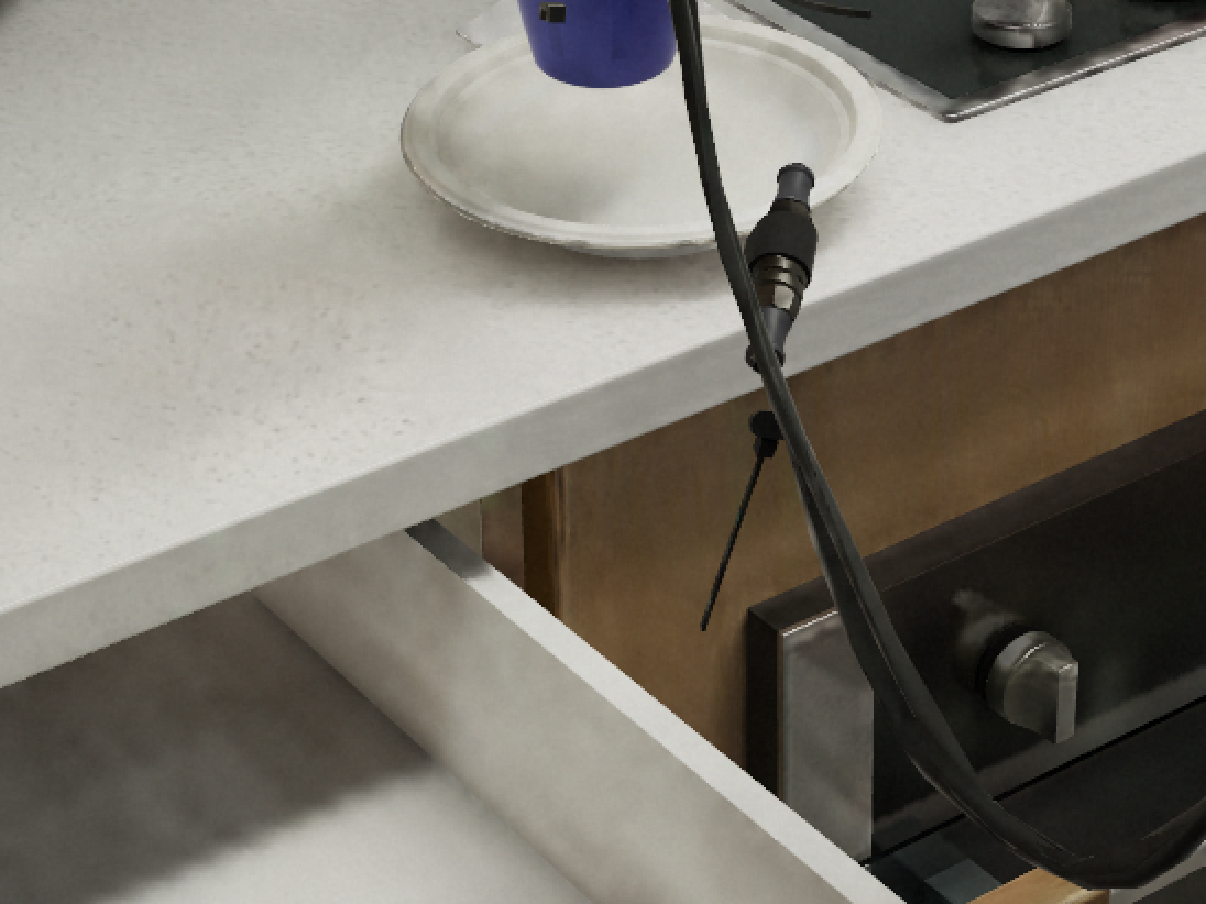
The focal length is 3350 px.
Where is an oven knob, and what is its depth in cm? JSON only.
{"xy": [1033, 658], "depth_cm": 130.1}
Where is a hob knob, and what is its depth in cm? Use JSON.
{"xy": [1031, 5], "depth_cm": 132.9}
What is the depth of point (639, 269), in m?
1.204
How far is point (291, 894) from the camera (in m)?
1.159
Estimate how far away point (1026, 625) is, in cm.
132.0
